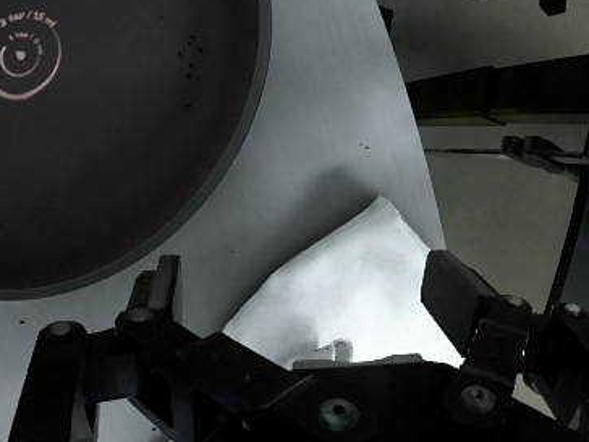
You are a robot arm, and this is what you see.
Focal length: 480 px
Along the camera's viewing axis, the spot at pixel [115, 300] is 311 millimetres out.
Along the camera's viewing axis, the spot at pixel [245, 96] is 253 millimetres out.
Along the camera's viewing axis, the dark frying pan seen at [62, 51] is 272 millimetres out.
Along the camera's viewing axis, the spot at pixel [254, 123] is 312 millimetres out.
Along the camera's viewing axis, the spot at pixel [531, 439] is 78 millimetres out.
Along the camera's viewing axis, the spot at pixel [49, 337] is 96 millimetres out.
